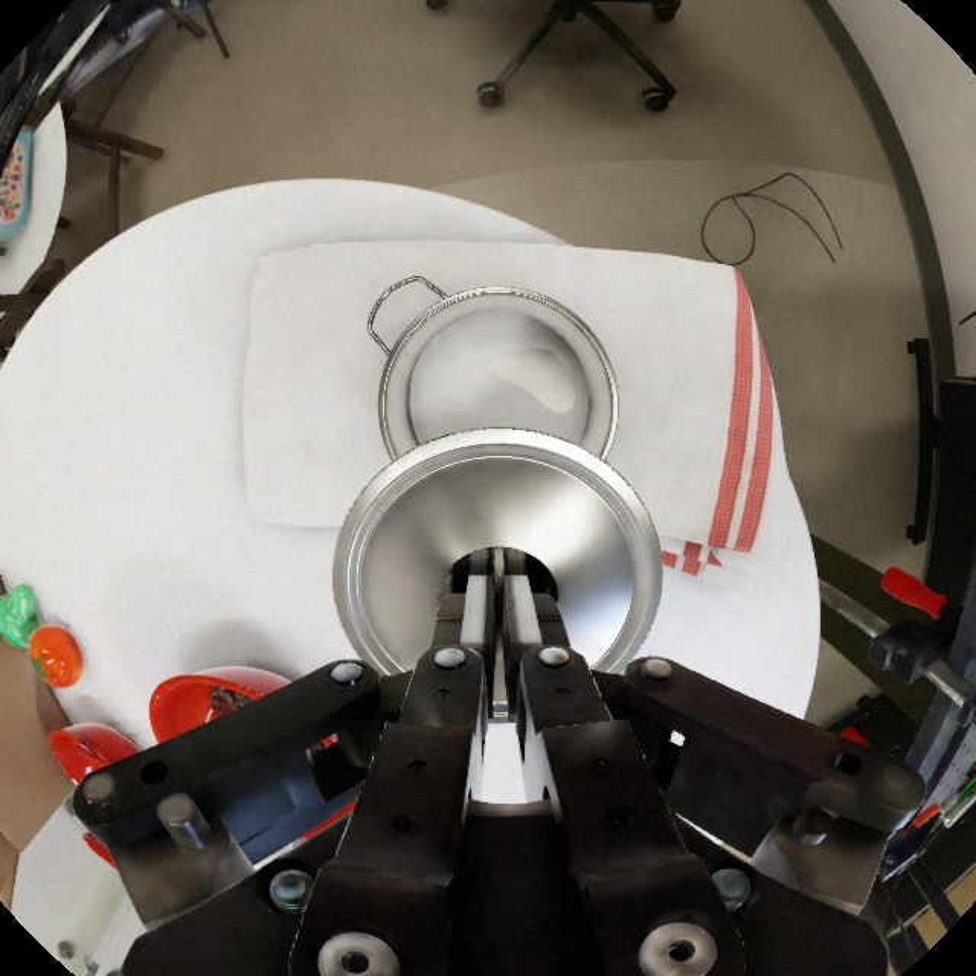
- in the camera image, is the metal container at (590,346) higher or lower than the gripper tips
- Higher.
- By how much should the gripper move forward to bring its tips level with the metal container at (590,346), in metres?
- 0.065 metres.
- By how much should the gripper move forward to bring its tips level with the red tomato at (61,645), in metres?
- 0.086 metres.
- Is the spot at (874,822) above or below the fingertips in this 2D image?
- Below.
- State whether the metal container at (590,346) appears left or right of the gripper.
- Right.
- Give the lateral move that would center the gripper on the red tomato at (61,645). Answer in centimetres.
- 37.2 centimetres to the left.
